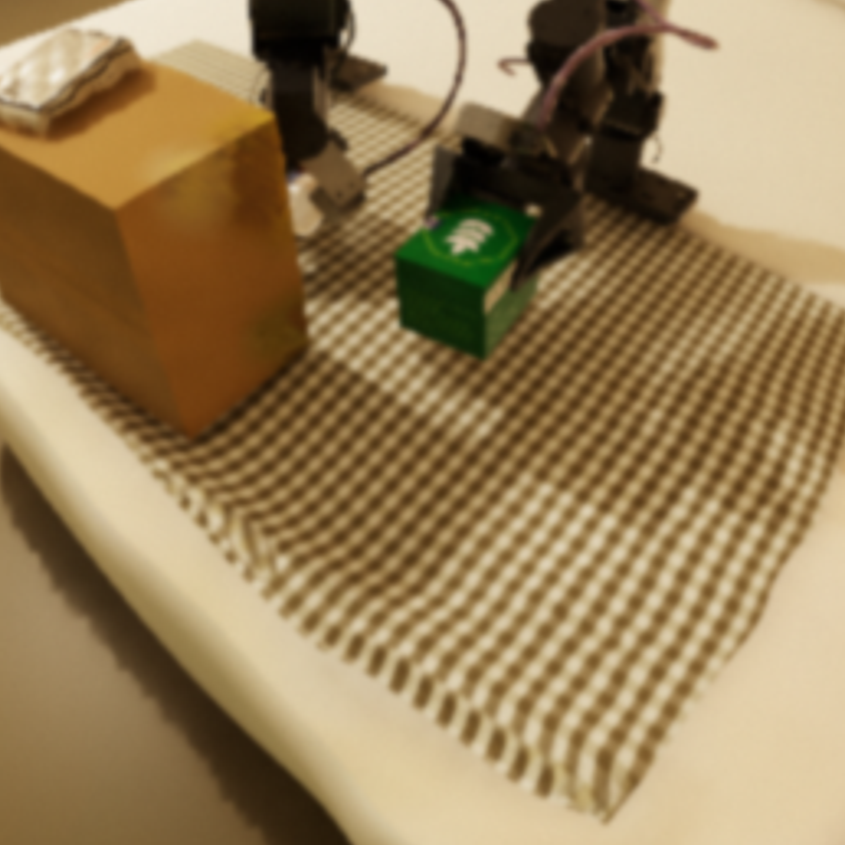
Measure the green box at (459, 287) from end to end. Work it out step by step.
Actual span ≈ 11.5 cm
Endpoints: (441, 343), (488, 203)
Span in the image = √((488 - 441)² + (343 - 203)²) = 148 px
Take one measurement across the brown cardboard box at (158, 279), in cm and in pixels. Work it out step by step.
Actual span ≈ 28.7 cm
Endpoints: (96, 91), (207, 425)
Span in the image = √((207 - 96)² + (425 - 91)²) = 352 px
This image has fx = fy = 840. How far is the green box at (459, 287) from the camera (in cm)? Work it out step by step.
Depth = focal length · actual span / span in the image = 840 · 11.5 / 148 = 65.3 cm
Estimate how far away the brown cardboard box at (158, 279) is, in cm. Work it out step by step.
Depth = focal length · actual span / span in the image = 840 · 28.7 / 352 = 68.5 cm
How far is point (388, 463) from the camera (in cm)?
67.0
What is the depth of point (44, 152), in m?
0.585
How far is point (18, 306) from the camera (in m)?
0.783
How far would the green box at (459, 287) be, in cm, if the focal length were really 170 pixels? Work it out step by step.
Depth = focal length · actual span / span in the image = 170 · 11.5 / 148 = 13.2 cm
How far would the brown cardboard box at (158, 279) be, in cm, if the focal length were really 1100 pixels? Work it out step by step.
Depth = focal length · actual span / span in the image = 1100 · 28.7 / 352 = 89.7 cm
